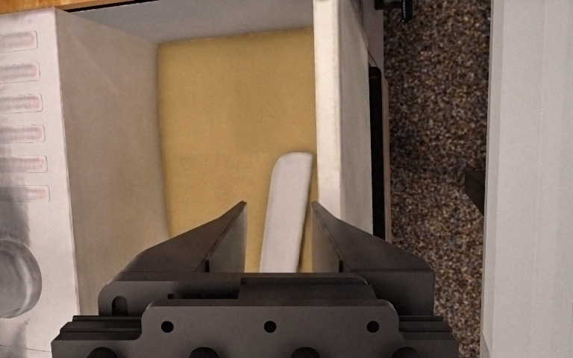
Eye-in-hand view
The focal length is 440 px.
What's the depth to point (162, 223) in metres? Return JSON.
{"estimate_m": 0.350}

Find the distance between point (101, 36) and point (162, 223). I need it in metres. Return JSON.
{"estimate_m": 0.146}

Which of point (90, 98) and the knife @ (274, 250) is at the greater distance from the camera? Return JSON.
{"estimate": "knife @ (274, 250)"}

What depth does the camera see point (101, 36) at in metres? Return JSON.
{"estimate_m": 0.282}

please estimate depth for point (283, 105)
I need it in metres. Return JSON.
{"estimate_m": 0.315}

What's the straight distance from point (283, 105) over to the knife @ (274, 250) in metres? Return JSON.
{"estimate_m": 0.107}

